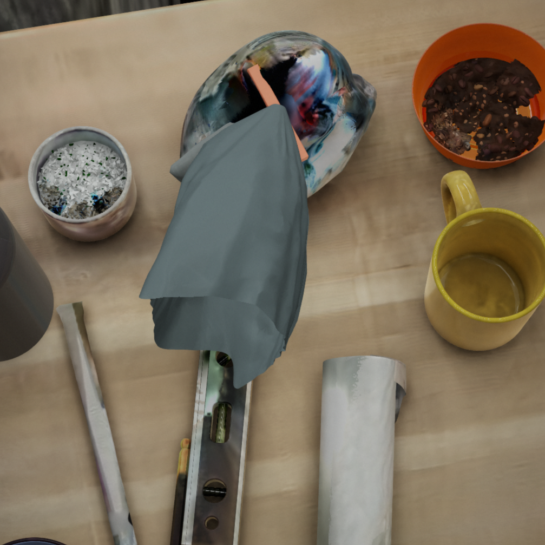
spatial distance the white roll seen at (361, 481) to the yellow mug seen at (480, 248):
21 centimeters.
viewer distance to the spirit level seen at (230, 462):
105 centimeters.
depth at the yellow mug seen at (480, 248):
109 centimeters.
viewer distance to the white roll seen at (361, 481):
100 centimeters.
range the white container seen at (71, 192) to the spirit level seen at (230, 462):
24 centimeters.
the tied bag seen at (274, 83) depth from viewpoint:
103 centimeters.
